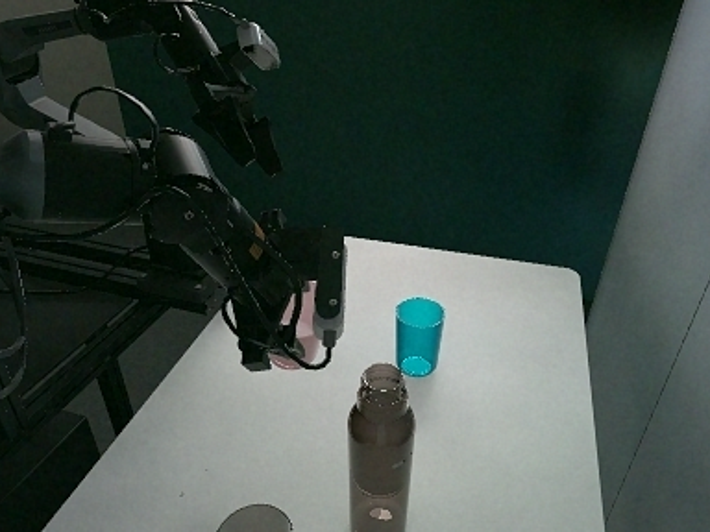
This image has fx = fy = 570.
If you stretched a string from the spot at (x=574, y=132) straight to the teal clear cup @ (x=424, y=314), how long would it be?
A: 2.74 m B: 1.41 m
B
Which one is more distant from the lens: the brown bottle @ (x=376, y=409) or the teal clear cup @ (x=424, y=314)?
A: the teal clear cup B: the brown bottle
A
Compare the depth of the spot at (x=518, y=285) and the spot at (x=514, y=185); which is closer to the camera?
A: the spot at (x=514, y=185) B: the spot at (x=518, y=285)
B
what depth is the spot at (x=335, y=196) at
A: 4.83 m B: 2.43 m C: 9.61 m
B
Measured from the camera, is the spot at (x=605, y=100) farther than the spot at (x=167, y=82)?
A: Yes B: No
B
